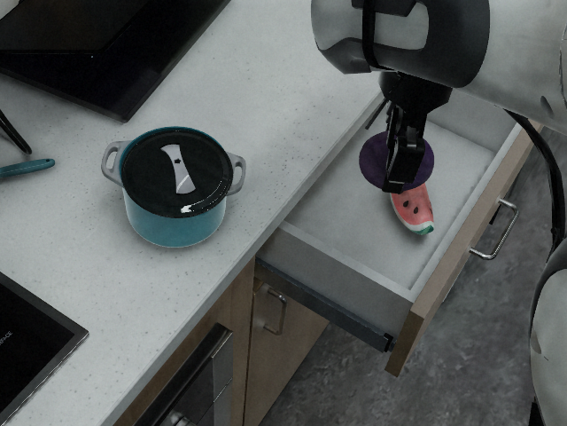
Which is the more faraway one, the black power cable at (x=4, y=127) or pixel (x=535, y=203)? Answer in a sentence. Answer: Of the two, the black power cable at (x=4, y=127) and pixel (x=535, y=203), the farther is pixel (x=535, y=203).
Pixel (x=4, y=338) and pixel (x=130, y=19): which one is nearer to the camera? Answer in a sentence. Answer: Measured from the camera, the closer of pixel (x=4, y=338) and pixel (x=130, y=19) is pixel (x=4, y=338).
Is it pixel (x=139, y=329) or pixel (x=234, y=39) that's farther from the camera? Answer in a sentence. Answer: Of the two, pixel (x=139, y=329) and pixel (x=234, y=39), the farther is pixel (x=234, y=39).
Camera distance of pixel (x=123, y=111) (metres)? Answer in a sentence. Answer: The distance between the lens and pixel (x=123, y=111) is 0.893 metres.
